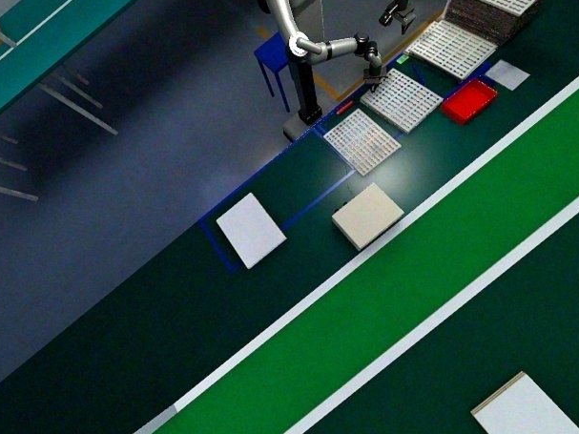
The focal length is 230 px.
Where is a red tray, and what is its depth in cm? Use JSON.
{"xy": [464, 105], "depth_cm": 110.7}
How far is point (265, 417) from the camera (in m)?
0.969
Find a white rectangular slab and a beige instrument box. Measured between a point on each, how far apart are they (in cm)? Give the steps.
White rectangular slab: at (384, 145), depth ≈ 113.2 cm
Beige instrument box: at (361, 210), depth ≈ 99.8 cm
Difference across the image ≈ 35.8 cm
Depth difference = 113.2 − 99.8 = 13.4 cm
Distance = √(difference across the image² + depth difference²) = √(35.8² + 13.4²) = 38.2 cm
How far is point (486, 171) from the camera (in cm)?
102.0
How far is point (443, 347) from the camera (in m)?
0.898
